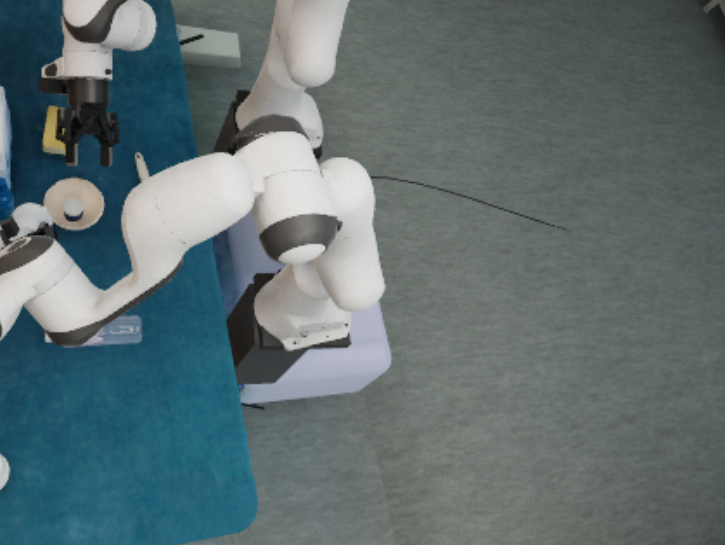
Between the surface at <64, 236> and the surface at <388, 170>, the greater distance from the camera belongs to the surface at <388, 170>.
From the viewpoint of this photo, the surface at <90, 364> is one hundred forty-four centimetres away.
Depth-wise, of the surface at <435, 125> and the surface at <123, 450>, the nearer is the surface at <123, 450>.
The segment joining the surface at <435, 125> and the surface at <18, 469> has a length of two hundred twenty-four centimetres.
